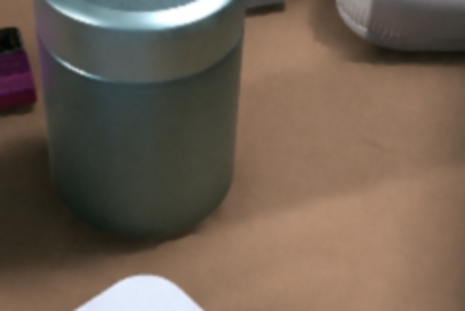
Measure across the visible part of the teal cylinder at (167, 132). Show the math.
True size ≈ 4.1 cm
Edges: (47, 134), (236, 132)
Apparent size = √((236 − 47)² + (134 − 132)²) = 189 px
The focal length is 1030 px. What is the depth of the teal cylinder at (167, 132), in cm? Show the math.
Depth = focal length × true size / apparent size = 1030 × 4.1 / 189 = 22.3 cm
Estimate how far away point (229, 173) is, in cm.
23.9
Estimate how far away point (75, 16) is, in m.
0.19
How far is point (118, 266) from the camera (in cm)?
22.9
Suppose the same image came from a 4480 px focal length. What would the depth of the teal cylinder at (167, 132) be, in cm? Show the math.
Depth = focal length × true size / apparent size = 4480 × 4.1 / 189 = 97.2 cm
